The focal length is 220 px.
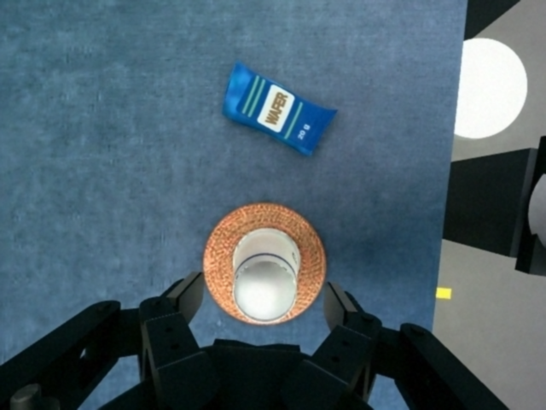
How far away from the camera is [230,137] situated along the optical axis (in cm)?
27.4

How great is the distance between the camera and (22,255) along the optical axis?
0.938 ft

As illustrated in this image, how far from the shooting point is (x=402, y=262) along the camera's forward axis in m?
0.280

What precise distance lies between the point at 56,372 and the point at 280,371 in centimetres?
6.6

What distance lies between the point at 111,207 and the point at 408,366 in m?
0.332

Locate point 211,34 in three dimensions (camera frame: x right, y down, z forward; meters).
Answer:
(-0.076, -0.209, 0.268)

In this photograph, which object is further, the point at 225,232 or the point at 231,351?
the point at 225,232

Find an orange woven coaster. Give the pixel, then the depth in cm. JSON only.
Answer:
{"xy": [309, 246], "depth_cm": 27.5}

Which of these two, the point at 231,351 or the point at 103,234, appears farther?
the point at 103,234

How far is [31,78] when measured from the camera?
0.896 feet

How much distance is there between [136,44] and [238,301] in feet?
1.065

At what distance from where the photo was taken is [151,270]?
285mm

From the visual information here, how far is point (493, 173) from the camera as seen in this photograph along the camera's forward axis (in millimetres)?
315

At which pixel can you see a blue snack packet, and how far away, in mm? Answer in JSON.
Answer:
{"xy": [269, 102], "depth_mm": 247}

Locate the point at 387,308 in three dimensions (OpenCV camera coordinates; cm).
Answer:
(14.9, 13.5, 28.4)

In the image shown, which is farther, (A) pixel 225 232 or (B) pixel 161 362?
(A) pixel 225 232

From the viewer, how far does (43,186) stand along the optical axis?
0.920 ft

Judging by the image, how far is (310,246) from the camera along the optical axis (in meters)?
0.275

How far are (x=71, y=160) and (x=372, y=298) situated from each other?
0.426 m
